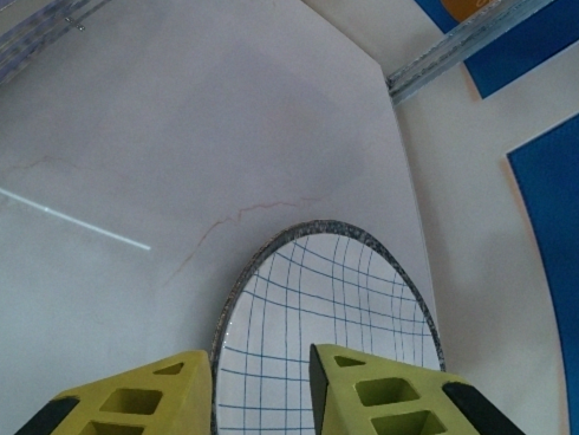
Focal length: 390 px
By my estimate, point (520, 188) is 465 millimetres from the camera.
The scene depth at point (254, 264) is 238 millimetres.
The distance between the lens and point (205, 343) is 222 millimetres.
When point (246, 374) and point (118, 72) are compared by camera distance, the farther is point (118, 72).
